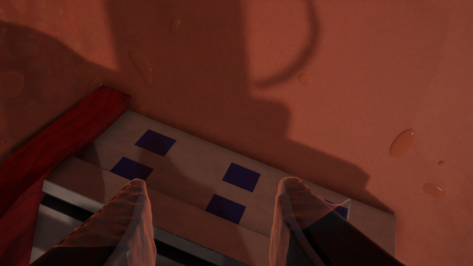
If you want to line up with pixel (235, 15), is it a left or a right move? I'd say right.
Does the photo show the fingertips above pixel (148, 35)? No.
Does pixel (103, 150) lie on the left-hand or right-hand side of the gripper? Confirmed: left.
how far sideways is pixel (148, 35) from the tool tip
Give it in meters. Close to 0.025 meters to the left.
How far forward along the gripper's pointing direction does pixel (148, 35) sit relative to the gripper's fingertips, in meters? Looks like 0.151 meters.
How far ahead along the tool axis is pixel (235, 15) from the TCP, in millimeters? Estimated 143 millimeters.
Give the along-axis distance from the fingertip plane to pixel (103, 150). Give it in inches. Something like 4.2 inches.
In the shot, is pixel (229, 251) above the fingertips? No.
